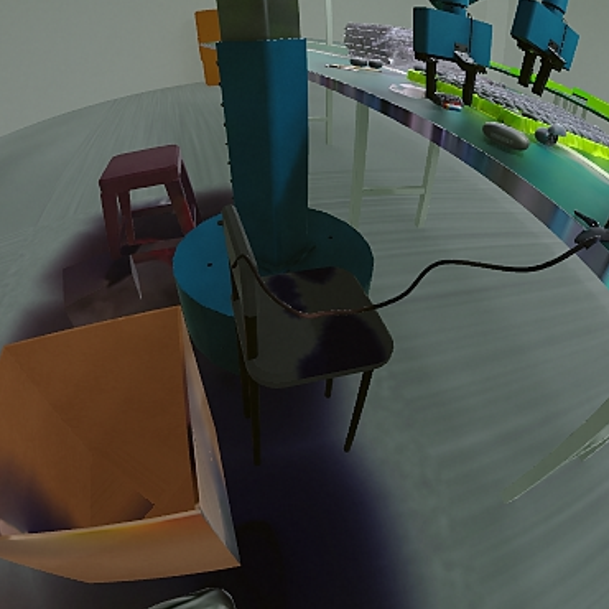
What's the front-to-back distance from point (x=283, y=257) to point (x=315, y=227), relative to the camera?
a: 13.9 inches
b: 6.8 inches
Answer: b
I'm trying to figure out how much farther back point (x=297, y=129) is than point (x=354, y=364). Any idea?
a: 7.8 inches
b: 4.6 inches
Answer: a
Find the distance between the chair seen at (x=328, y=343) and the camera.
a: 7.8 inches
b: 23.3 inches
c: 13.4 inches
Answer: b
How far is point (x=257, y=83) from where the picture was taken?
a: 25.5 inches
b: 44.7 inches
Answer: a
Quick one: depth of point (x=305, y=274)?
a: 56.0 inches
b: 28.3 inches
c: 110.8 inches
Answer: b
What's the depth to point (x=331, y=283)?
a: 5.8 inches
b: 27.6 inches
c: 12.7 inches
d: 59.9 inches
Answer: b
